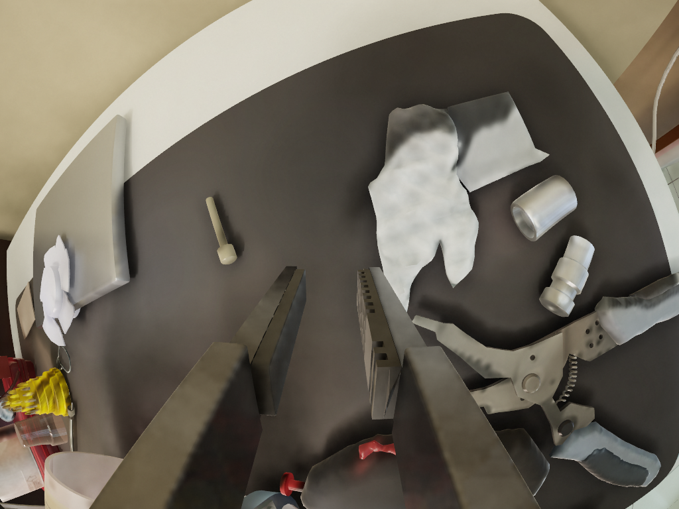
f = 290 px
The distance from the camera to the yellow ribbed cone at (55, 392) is 0.172m.
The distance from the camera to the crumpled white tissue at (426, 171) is 0.119m.
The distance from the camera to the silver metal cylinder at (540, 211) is 0.099m.
